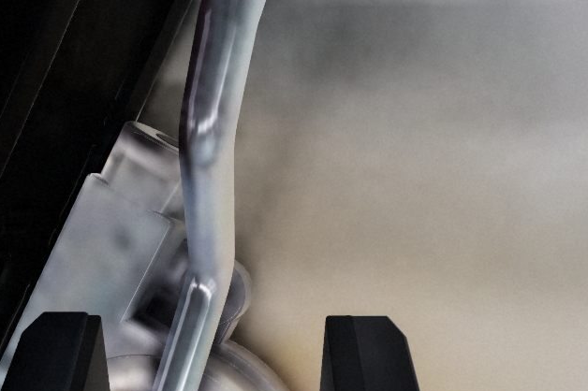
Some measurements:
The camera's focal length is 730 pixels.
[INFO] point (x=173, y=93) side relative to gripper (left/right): left
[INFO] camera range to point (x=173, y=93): 19.2cm
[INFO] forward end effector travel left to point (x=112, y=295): 5.9cm
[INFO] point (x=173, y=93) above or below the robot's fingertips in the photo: above
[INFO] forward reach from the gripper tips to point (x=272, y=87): 9.2cm
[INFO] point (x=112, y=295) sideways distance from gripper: left: 2.9cm
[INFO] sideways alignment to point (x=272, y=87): right: 1.1cm
